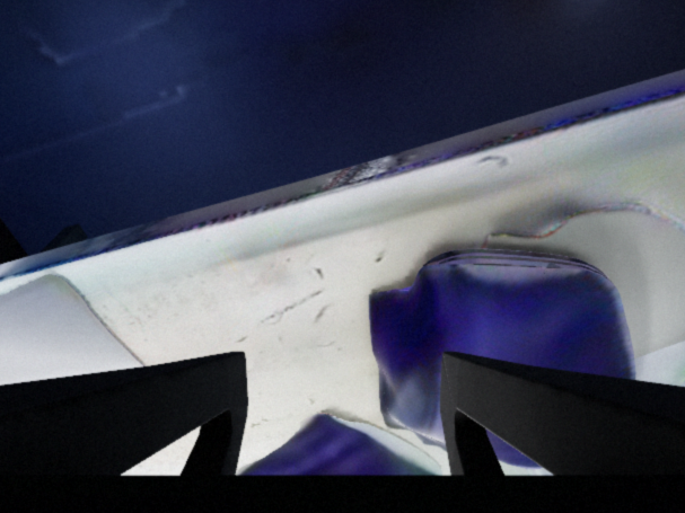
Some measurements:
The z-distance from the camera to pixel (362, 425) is 47.2 centimeters.
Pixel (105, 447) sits 5.1 centimeters from the camera.
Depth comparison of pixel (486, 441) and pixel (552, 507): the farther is pixel (486, 441).
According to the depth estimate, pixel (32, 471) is 4.1 centimeters from the camera.
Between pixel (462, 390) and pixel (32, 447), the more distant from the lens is pixel (462, 390).
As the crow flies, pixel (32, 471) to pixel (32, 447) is 0.2 centimeters.
